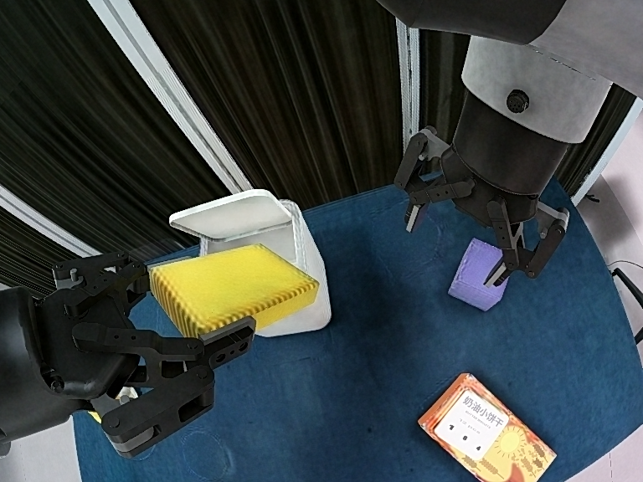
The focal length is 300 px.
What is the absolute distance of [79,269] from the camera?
6.00 inches

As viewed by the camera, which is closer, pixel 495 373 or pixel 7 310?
pixel 7 310

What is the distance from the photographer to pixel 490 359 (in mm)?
371

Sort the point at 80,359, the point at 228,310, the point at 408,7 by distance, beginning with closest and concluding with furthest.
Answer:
the point at 408,7, the point at 80,359, the point at 228,310

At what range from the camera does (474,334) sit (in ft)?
1.293

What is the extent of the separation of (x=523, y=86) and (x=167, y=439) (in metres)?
0.653

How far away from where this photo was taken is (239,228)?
0.363m

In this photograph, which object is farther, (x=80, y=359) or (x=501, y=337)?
(x=501, y=337)

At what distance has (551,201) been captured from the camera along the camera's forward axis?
0.449m

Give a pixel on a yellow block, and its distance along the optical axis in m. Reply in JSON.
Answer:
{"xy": [254, 268], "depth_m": 0.215}

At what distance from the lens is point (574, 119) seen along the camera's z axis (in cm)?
10.2

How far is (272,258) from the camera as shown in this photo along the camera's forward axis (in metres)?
0.234

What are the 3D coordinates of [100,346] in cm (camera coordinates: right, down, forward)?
(-10.3, 4.9, 10.7)

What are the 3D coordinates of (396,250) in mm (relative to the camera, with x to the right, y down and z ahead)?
(123, 16, 482)

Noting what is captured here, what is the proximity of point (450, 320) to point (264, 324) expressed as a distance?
33.1cm

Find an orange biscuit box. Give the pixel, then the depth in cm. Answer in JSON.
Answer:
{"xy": [480, 439], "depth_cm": 28.7}

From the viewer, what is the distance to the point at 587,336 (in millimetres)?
335

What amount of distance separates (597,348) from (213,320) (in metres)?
0.556

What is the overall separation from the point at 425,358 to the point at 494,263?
0.554 feet
